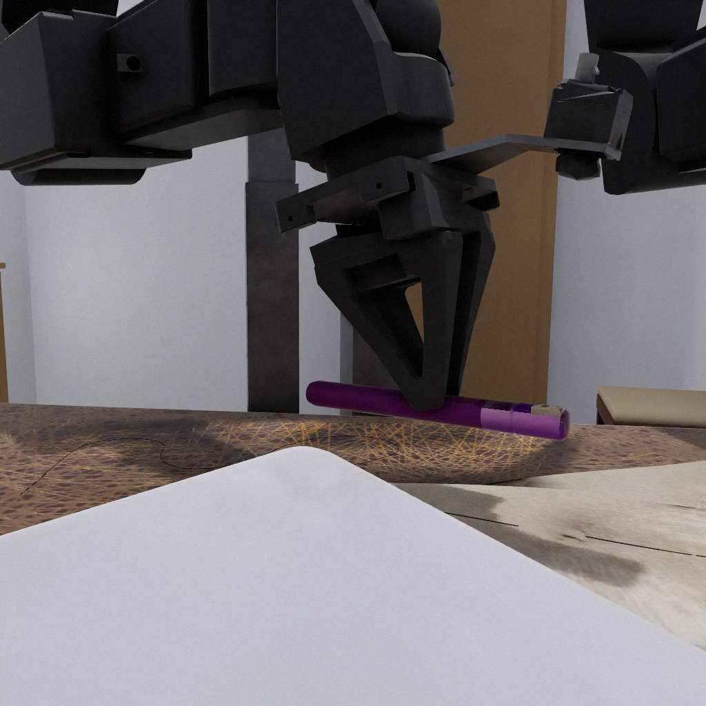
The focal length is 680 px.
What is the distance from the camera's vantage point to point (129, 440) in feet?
1.578

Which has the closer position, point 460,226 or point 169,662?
point 169,662

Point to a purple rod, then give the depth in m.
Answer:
(539, 427), 0.279 m

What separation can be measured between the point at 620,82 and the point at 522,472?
0.981ft

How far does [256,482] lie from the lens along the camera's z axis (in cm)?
19.9

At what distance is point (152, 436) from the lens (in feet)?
1.616

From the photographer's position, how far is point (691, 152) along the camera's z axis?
0.443m

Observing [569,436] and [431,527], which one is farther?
[569,436]

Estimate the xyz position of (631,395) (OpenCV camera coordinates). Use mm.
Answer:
(833, 127, 2022)

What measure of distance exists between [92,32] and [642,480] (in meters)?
0.427

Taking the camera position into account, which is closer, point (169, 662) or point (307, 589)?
point (169, 662)

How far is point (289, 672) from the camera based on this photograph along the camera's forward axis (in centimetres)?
13.0

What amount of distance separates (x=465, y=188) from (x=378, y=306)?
2.75 inches

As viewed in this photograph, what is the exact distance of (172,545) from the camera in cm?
16.2

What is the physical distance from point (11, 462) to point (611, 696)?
39.7 centimetres

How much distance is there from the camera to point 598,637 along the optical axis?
0.516ft

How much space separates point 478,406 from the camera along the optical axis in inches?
11.67

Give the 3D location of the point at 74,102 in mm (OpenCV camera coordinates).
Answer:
(-170, -153, 412)
